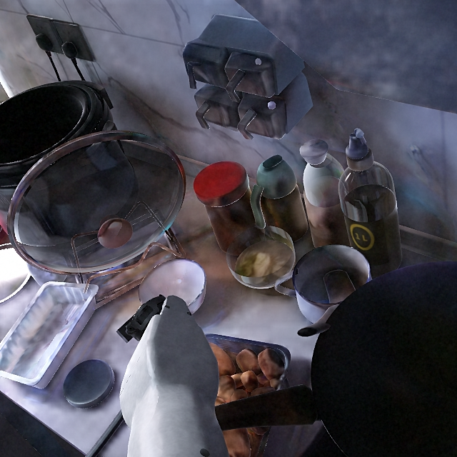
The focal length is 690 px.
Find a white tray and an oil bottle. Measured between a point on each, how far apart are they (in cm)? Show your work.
White tray: pixel (53, 318), depth ≈ 134.1 cm
Oil bottle: pixel (361, 207), depth ≈ 108.8 cm
Difference across the image ≈ 58.8 cm
Depth difference = 134.1 - 108.8 = 25.3 cm
Total distance = √(difference across the image² + depth difference²) = √(58.8² + 25.3²) = 64.0 cm
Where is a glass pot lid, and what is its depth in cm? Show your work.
Location: (76, 219)
Edges: (11, 244), (179, 160)
Size in the image = √((179 - 11)² + (244 - 160)²) = 188 px
Real size ≈ 33.1 cm
Depth = focal length · real size / size in the image = 690 · 33.1 / 188 = 121.5 cm
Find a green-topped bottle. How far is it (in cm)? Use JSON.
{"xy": [289, 209], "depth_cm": 125.9}
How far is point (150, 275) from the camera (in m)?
1.284
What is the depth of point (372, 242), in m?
1.144
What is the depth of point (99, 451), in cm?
111.1
